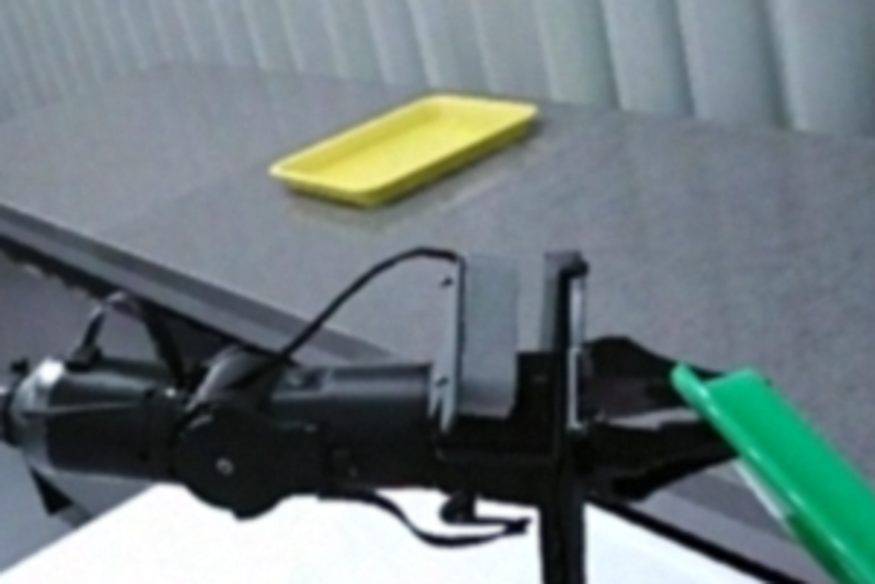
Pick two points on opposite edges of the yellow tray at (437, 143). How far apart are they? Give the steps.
Real size ~ 31.4 cm
Opposite edges: (309, 191), (511, 103)
Size in pixels = sqrt((511 - 309)**2 + (191 - 103)**2) = 220 px
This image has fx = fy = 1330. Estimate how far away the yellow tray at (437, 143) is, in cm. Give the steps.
Distance from the camera = focal length * real size / size in pixels = 1330 * 31.4 / 220 = 189.8 cm
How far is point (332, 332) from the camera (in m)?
1.388
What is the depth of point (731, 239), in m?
1.349
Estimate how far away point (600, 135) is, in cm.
175.5
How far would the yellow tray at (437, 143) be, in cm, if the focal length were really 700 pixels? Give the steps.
Distance from the camera = focal length * real size / size in pixels = 700 * 31.4 / 220 = 99.9 cm
